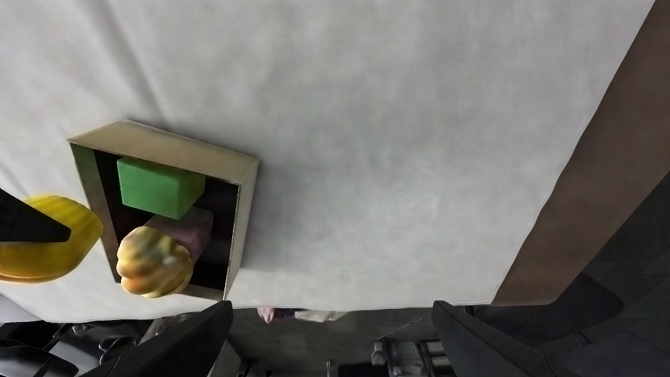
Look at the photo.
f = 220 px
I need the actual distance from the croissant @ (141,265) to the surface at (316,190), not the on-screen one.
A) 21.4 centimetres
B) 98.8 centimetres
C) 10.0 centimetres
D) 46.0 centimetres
A)
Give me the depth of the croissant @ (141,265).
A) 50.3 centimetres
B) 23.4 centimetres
B)
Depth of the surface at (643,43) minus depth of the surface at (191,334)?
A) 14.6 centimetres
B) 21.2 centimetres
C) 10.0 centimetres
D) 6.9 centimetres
A)
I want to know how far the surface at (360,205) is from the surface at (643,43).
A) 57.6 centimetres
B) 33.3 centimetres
B)
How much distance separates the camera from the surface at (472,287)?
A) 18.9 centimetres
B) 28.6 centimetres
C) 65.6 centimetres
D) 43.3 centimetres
D)
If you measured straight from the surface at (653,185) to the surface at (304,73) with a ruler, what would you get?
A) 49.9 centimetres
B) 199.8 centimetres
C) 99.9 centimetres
A)
